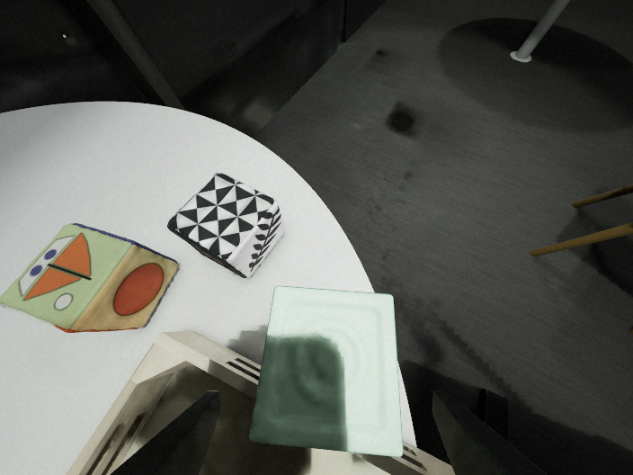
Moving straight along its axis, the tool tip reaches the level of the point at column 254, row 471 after 3 inches.
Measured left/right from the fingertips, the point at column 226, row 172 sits 6 inches to the left.
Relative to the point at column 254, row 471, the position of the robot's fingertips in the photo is higher.
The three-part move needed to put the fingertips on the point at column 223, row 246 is 4 inches to the left, 1 inch up and 4 inches forward.
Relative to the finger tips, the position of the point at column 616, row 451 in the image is lower.
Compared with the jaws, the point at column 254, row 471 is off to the left.
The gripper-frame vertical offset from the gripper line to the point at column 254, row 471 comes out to 6 inches down.
